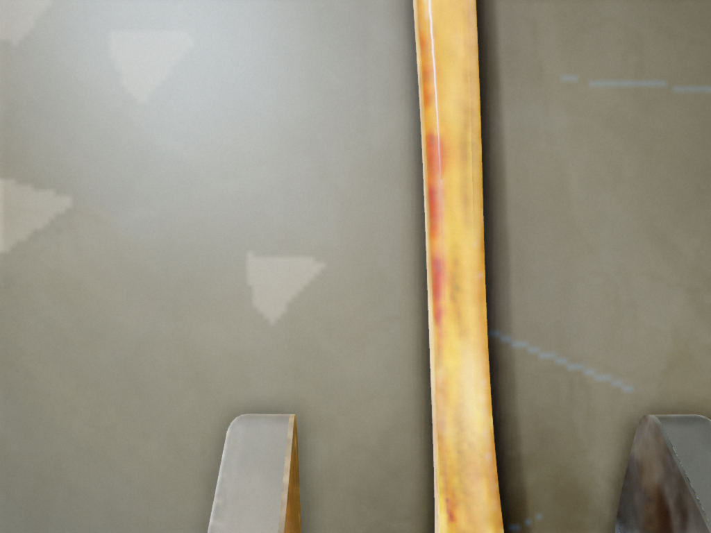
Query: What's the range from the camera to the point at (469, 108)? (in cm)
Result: 10.3
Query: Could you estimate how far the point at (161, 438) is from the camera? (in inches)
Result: 4.2
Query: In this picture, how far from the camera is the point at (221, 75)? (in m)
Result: 0.119
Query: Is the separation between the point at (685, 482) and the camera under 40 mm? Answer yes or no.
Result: No.
